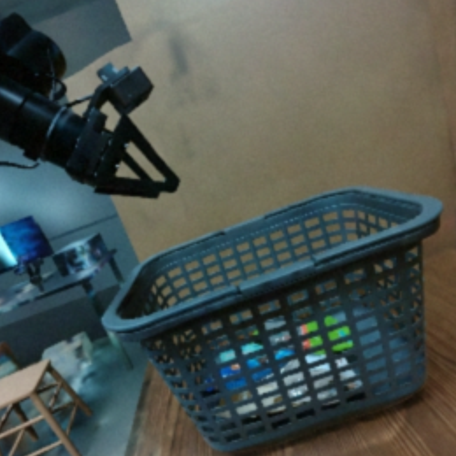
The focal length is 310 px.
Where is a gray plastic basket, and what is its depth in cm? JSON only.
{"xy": [374, 365], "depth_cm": 50.3}
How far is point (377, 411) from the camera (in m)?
0.459
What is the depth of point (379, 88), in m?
0.662
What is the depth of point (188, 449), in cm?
51.0
